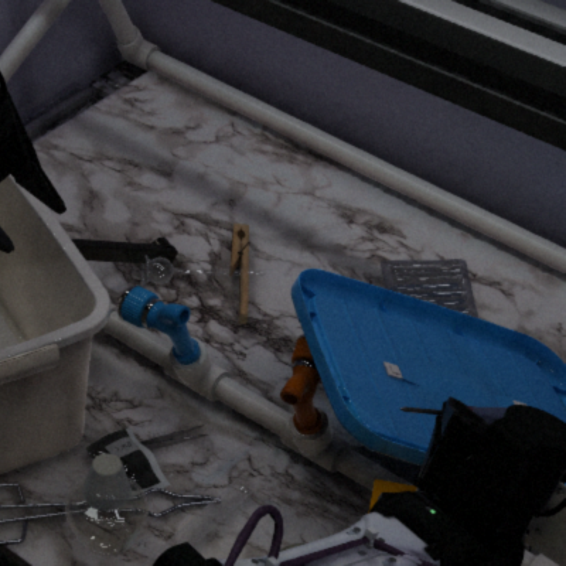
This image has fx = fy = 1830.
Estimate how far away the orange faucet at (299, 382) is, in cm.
177.5
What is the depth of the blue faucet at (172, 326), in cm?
192.8
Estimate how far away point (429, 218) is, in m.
2.092
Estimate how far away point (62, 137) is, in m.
2.206
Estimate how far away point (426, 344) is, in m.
1.796
